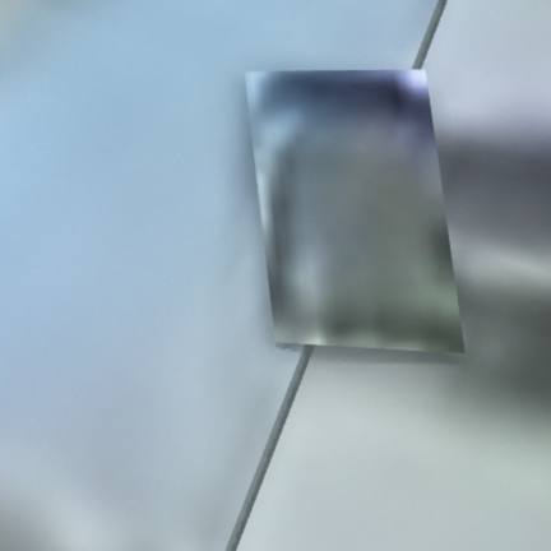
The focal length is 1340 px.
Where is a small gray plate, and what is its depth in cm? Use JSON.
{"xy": [320, 166], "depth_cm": 25.4}
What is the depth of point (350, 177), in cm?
25.3
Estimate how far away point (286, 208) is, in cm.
25.1
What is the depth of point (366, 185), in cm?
25.2
